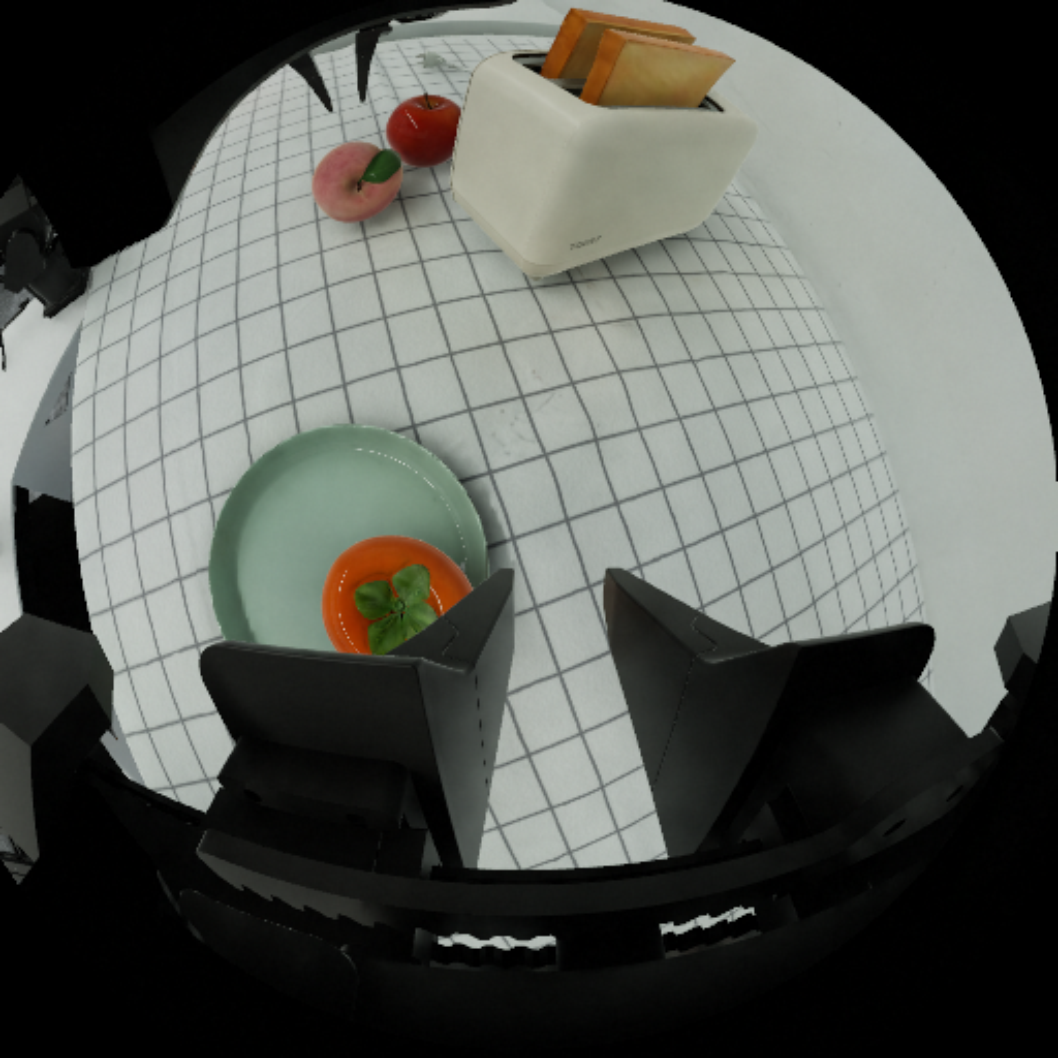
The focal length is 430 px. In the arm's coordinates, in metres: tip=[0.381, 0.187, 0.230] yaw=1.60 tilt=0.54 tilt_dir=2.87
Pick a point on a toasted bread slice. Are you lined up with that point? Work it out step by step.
Toasted bread slice: at (614, 73)
Where the gripper would land: (493, 588)
Gap right in the picture ~ 0.039 m
Gap up in the picture ~ 0.270 m
Picture right, in the arm's axes = (cos(yaw), sin(yaw)) = (cos(1.60), sin(1.60)) = (-0.029, 1.000)
Picture up, in the arm's axes = (-sin(yaw), cos(yaw)) = (-1.000, -0.029)
Move = gap right * picture right + gap up * picture up = 0.039 * (-0.029, 1.000) + 0.270 * (-1.000, -0.029) = (-0.271, 0.031) m
New position = tip + move = (0.381, 0.187) + (-0.271, 0.031) = (0.110, 0.218) m
Distance to move = sqrt((-0.271)**2 + 0.031**2) = 0.273 m
Lined up (within 0.02 m)? 0.273 >= 0.02, so no
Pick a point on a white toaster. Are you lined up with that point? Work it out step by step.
White toaster: at (556, 201)
Where the gripper would land: (493, 588)
Gap right in the picture ~ 0.023 m
Gap up in the picture ~ 0.228 m
Picture right, in the arm's axes = (cos(yaw), sin(yaw)) = (cos(1.60), sin(1.60)) = (-0.029, 1.000)
Picture up, in the arm's axes = (-sin(yaw), cos(yaw)) = (-1.000, -0.029)
Move = gap right * picture right + gap up * picture up = 0.023 * (-0.029, 1.000) + 0.228 * (-1.000, -0.029) = (-0.229, 0.016) m
New position = tip + move = (0.381, 0.187) + (-0.229, 0.016) = (0.152, 0.203) m
Distance to move = sqrt((-0.229)**2 + 0.016**2) = 0.230 m
Lined up (within 0.02 m)? 0.230 >= 0.02, so no
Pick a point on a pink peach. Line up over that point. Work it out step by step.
Pink peach: at (352, 187)
Where the gripper would land: (493, 588)
Gap right in the picture ~ -0.127 m
Gap up in the picture ~ 0.307 m
Picture right, in the arm's axes = (cos(yaw), sin(yaw)) = (cos(1.60), sin(1.60)) = (-0.029, 1.000)
Picture up, in the arm's axes = (-sin(yaw), cos(yaw)) = (-1.000, -0.029)
Move = gap right * picture right + gap up * picture up = -0.127 * (-0.029, 1.000) + 0.307 * (-1.000, -0.029) = (-0.303, -0.136) m
New position = tip + move = (0.381, 0.187) + (-0.303, -0.136) = (0.078, 0.051) m
Distance to move = sqrt((-0.303)**2 + (-0.136)**2) = 0.332 m
Lined up before moving (within 0.02 m)? 0.332 >= 0.02, so no
